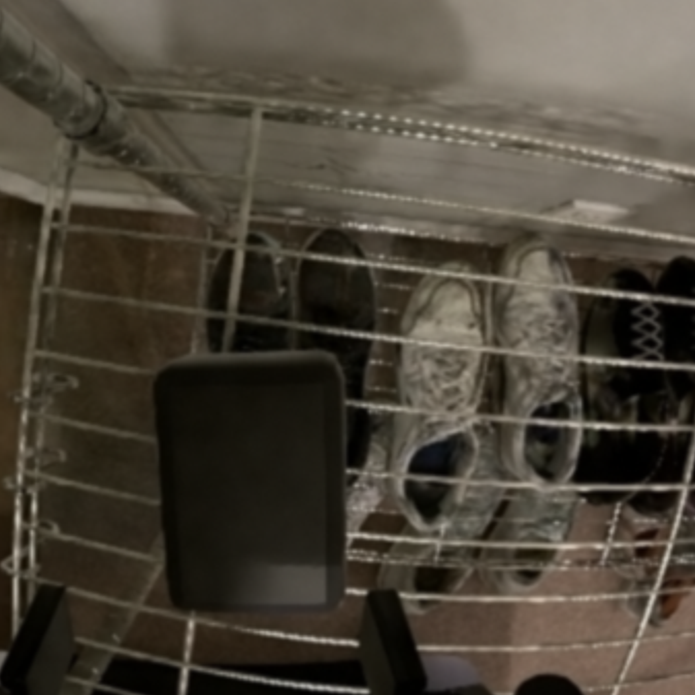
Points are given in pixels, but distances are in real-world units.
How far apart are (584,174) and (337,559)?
0.351 metres

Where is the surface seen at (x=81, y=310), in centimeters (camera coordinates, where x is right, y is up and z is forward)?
(-38.7, 4.6, 81.0)

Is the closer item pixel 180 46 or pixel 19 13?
pixel 19 13

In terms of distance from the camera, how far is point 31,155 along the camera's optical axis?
0.511m

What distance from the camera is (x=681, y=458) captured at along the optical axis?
0.698 metres

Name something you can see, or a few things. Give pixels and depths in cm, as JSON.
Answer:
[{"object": "dark grey box", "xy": [258, 417], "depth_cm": 21.2}]

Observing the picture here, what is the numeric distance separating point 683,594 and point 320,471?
93.9 cm

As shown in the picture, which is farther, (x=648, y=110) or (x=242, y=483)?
(x=648, y=110)

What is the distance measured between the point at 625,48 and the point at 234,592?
0.267 m

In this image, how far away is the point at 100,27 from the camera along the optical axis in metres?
0.217

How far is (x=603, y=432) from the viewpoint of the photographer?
25.71 inches

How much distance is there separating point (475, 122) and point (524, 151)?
7.0 centimetres

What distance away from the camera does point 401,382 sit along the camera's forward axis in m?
0.667

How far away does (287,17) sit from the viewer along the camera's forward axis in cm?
21.0

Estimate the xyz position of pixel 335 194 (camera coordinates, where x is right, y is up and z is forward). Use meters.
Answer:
(-0.012, 0.163, 0.627)

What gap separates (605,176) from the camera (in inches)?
16.86

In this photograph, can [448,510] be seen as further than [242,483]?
Yes

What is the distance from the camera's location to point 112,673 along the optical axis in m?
0.810
